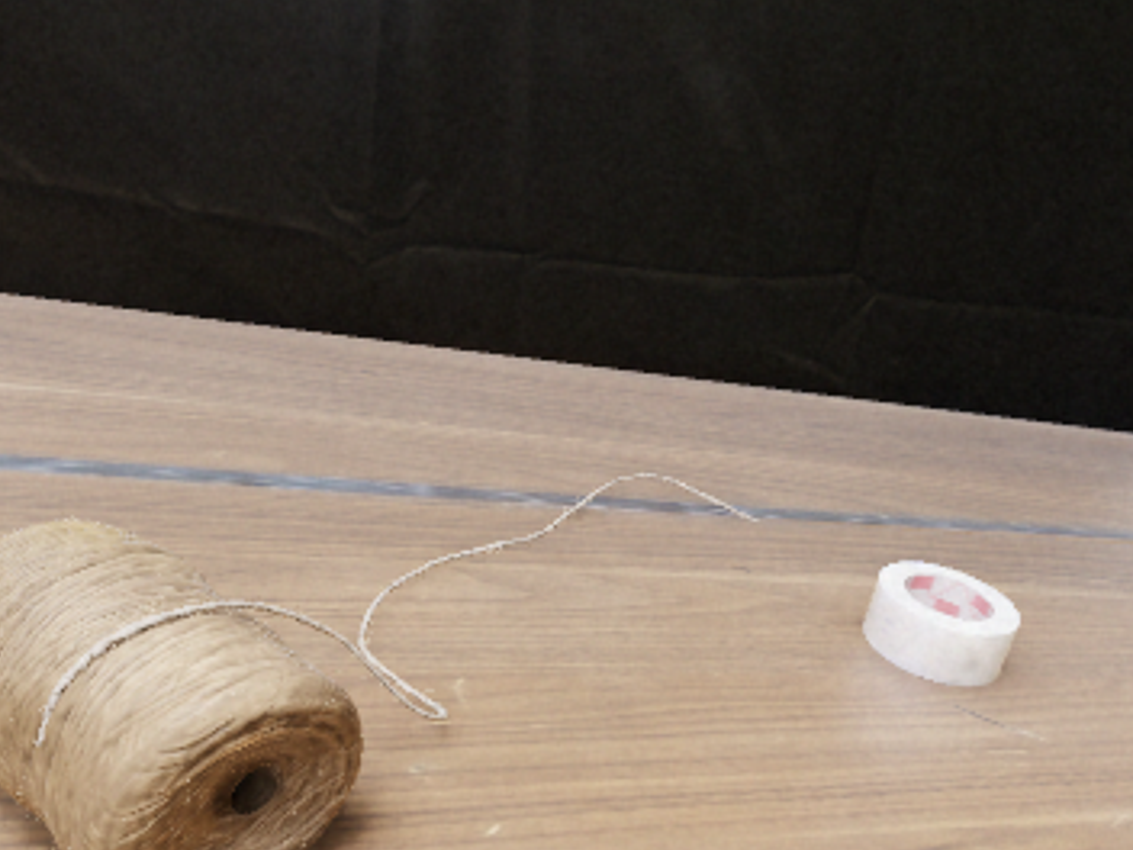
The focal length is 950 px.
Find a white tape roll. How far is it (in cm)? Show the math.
Pixel: (918, 635)
Edge pixels: (871, 602), (1010, 648)
Size in the image = √((1010 - 871)² + (648 - 602)²) = 146 px
Real size ≈ 6.4 cm
Distance = focal length · real size / size in the image = 950 · 6.4 / 146 = 41.6 cm
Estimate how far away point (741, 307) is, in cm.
78.9
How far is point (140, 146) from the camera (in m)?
0.611
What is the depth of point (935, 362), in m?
0.887
